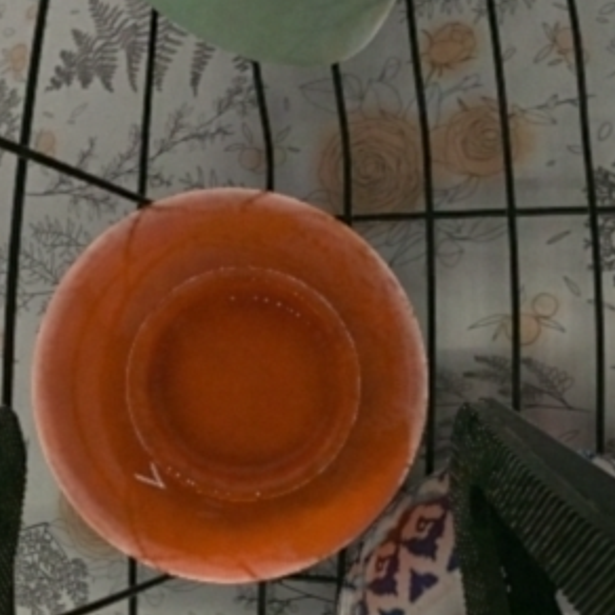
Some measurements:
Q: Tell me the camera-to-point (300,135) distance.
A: About 24.7 cm.
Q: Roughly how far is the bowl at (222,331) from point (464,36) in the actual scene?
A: About 16.0 cm.
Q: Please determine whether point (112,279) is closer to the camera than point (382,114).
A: Yes.
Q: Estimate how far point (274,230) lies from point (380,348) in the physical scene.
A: About 3.6 cm.
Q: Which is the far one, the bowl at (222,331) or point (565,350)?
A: Point (565,350).
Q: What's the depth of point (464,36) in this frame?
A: About 23.2 cm.
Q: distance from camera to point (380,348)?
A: About 15.3 cm.
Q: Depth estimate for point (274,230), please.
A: About 15.5 cm.
